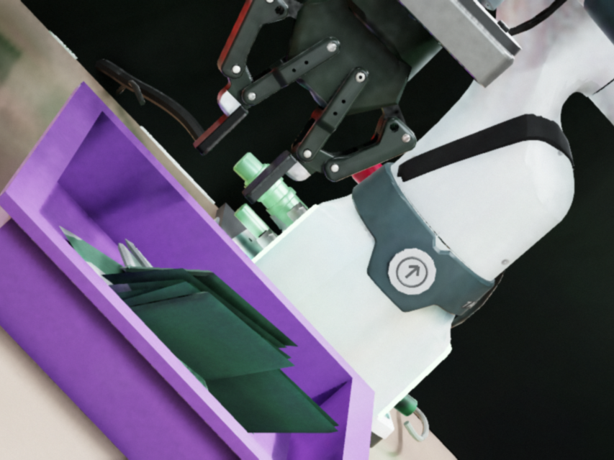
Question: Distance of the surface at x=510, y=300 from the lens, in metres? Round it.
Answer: It's about 2.3 m away.

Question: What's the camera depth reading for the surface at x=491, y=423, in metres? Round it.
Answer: Estimated at 2.3 m.

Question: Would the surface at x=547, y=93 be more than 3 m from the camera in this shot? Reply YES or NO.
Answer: NO.

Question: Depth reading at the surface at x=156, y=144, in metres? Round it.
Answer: The surface at x=156, y=144 sits about 2.3 m away.

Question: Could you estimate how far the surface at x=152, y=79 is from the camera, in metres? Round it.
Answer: It's about 2.3 m away.

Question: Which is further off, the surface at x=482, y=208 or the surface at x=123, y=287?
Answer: The surface at x=482, y=208 is deeper.

